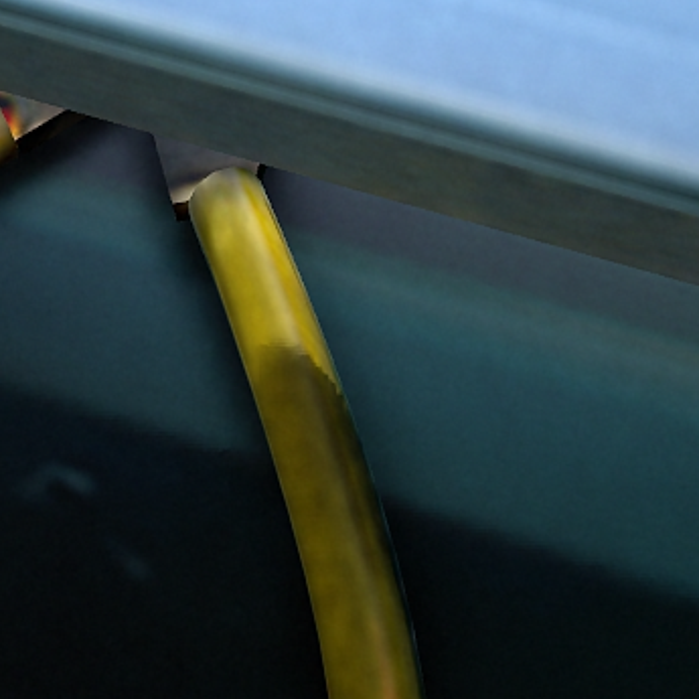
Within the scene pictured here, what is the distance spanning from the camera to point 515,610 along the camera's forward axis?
0.460ft

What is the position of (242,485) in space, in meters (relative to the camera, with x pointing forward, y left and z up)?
(0.144, 0.012, -0.015)

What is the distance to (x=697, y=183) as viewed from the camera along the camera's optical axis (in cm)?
9.6

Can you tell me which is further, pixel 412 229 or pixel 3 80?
pixel 412 229

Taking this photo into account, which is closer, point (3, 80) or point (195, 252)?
point (3, 80)

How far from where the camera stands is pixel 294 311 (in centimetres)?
14.1

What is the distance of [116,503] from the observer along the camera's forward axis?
143 mm

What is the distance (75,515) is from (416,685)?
0.041 metres

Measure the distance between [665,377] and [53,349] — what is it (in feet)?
0.224

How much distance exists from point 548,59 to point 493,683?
6.8 cm

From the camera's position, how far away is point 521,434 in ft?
0.483

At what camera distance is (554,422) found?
148 mm

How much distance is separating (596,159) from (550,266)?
0.059 meters

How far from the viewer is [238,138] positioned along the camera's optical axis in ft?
0.348

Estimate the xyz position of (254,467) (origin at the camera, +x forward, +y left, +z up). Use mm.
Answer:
(145, 10, -13)

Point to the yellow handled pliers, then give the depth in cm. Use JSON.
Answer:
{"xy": [229, 213], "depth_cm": 14.4}

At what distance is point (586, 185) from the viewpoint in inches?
3.78
